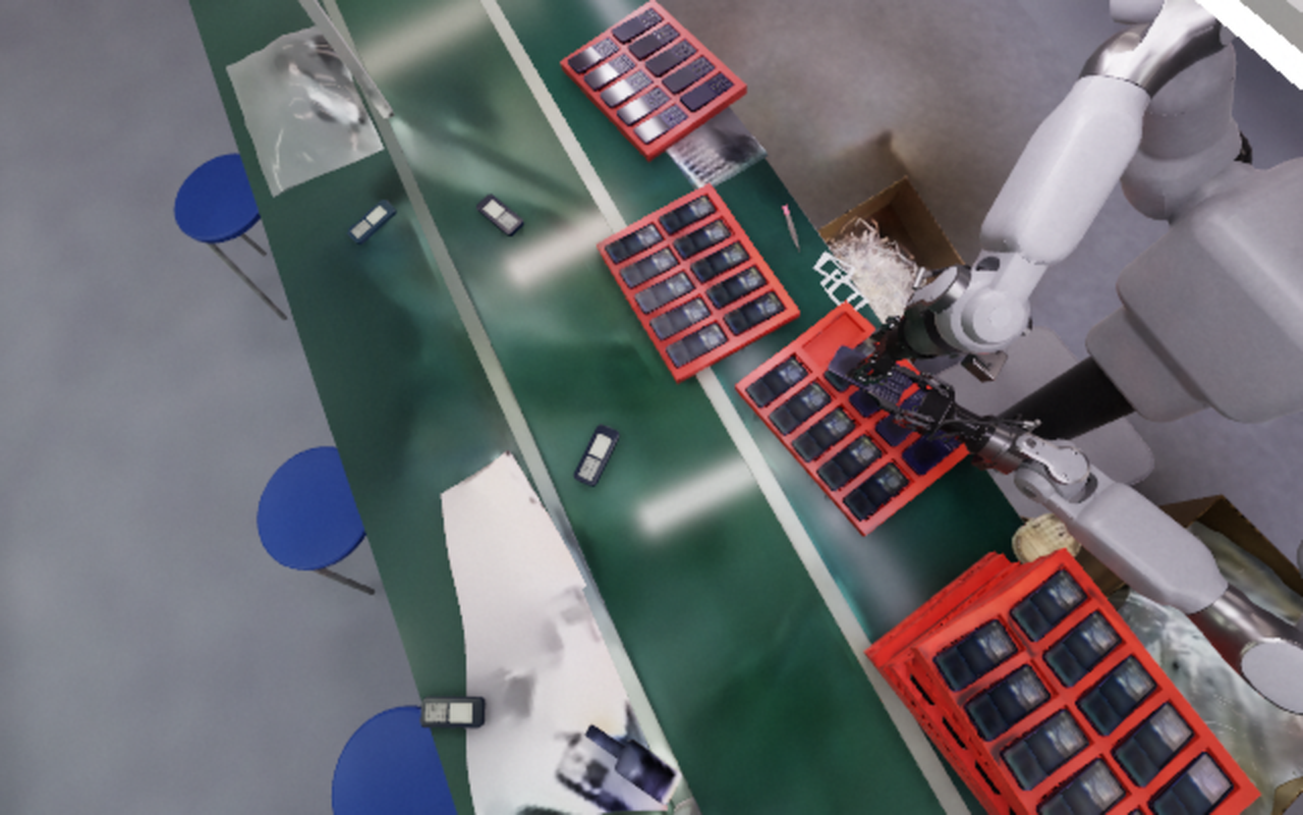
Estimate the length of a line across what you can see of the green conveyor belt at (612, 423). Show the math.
Physical size ≈ 36.8 cm
Edge pixels: (543, 463), (695, 376)
Apparent size = √((695 - 543)² + (463 - 376)²) = 175 px
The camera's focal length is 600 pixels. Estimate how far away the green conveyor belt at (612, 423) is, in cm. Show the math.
Depth = focal length · physical size / apparent size = 600 · 36.8 / 175 = 126.2 cm
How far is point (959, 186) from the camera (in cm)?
209.8
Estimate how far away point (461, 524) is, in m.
1.23
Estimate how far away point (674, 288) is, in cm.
130.7
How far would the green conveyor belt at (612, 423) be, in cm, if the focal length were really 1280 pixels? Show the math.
Depth = focal length · physical size / apparent size = 1280 · 36.8 / 175 = 269.2 cm
